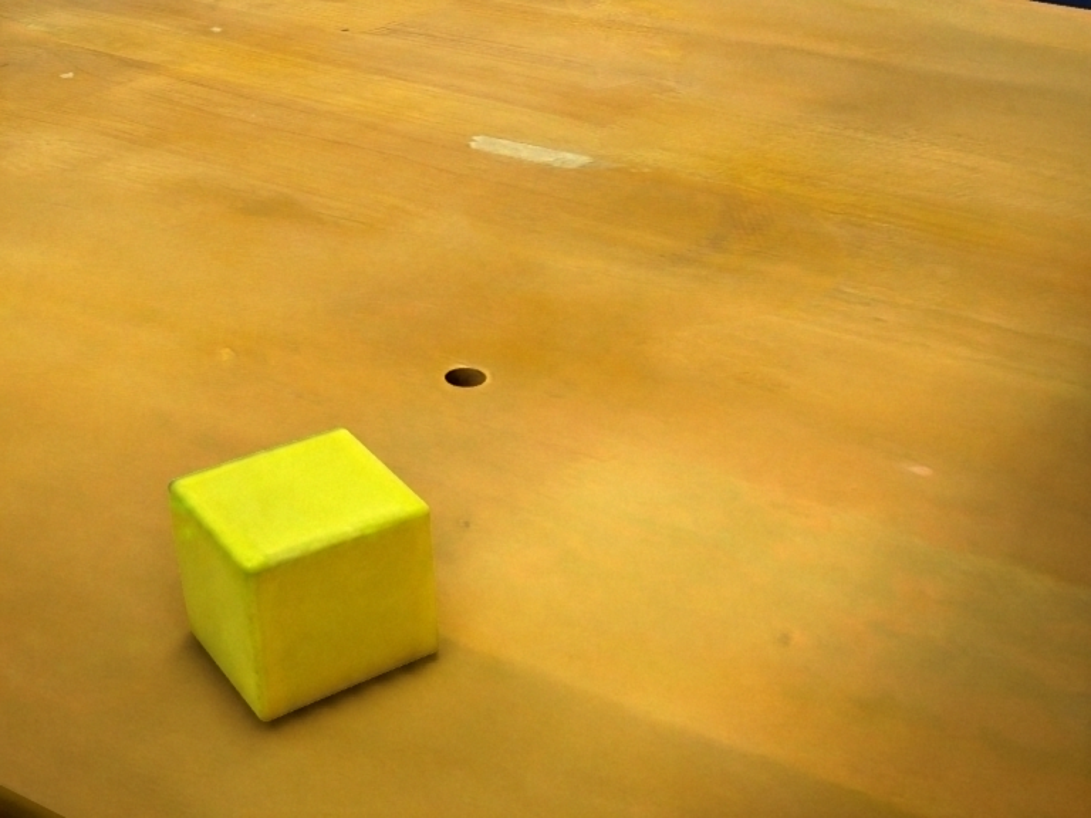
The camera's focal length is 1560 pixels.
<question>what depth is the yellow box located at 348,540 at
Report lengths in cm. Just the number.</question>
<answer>24.6</answer>
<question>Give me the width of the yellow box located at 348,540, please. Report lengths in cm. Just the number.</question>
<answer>4.4</answer>
